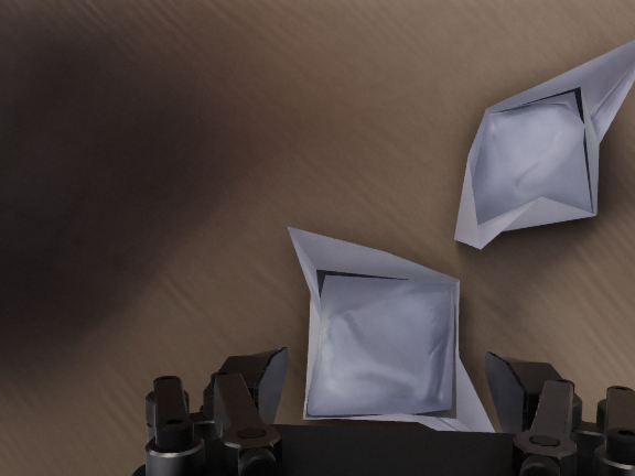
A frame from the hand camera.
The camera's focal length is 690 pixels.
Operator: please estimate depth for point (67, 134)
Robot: Depth: 270mm.
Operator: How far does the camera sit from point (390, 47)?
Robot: 264mm, roughly.
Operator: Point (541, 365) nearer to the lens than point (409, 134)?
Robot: yes
